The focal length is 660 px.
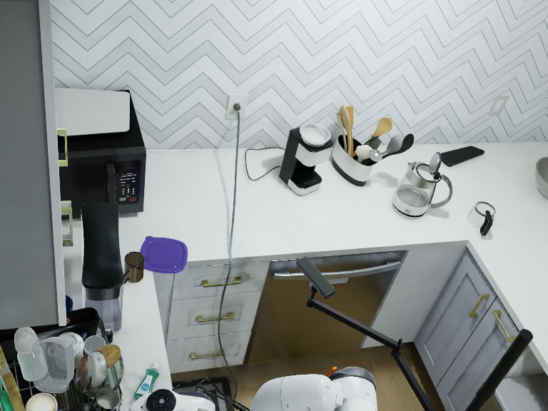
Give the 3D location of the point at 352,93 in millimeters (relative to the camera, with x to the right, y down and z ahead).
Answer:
(344, -495, 2905)

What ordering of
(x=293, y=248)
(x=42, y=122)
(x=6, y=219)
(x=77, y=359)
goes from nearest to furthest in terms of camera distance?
(x=42, y=122) < (x=6, y=219) < (x=77, y=359) < (x=293, y=248)

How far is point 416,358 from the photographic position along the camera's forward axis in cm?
349.2

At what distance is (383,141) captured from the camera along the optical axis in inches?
124.87

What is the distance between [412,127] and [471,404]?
1.666 m

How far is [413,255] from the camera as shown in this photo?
2823mm

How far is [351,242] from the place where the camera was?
267.7 centimetres

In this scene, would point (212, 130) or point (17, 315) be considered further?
point (212, 130)

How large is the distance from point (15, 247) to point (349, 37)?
5.533ft

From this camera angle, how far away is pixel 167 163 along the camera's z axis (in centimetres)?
281.4

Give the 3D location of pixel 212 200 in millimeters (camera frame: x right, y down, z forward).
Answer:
(-250, -19, 2703)

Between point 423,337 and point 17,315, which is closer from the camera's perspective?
point 17,315

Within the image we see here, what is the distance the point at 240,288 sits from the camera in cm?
267.9

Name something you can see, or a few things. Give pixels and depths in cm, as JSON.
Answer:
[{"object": "utensil holder", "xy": [344, 154], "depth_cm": 290.1}, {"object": "cabinet door", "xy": [47, 39], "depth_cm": 114.8}, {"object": "glass electric kettle", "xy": [410, 195], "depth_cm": 277.0}]

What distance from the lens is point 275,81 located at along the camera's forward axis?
9.035 feet

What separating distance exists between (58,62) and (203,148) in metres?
0.731

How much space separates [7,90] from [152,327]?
3.877 ft

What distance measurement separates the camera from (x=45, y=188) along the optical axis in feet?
4.565
